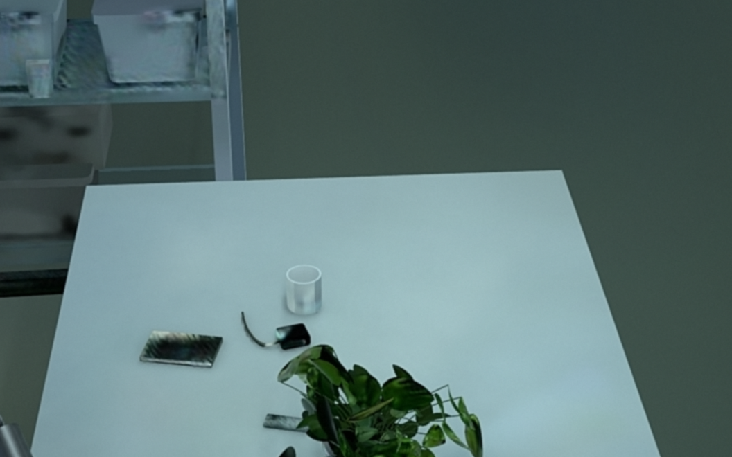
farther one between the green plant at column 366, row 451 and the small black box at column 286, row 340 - The small black box.
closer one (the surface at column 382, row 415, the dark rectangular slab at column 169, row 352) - The surface at column 382, row 415.
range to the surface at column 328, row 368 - 8.7 feet.
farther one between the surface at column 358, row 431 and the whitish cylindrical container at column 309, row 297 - The whitish cylindrical container at column 309, row 297.
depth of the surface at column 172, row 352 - 10.5 feet.
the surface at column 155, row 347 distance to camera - 10.5 feet.
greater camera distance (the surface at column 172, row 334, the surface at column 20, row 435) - The surface at column 172, row 334.
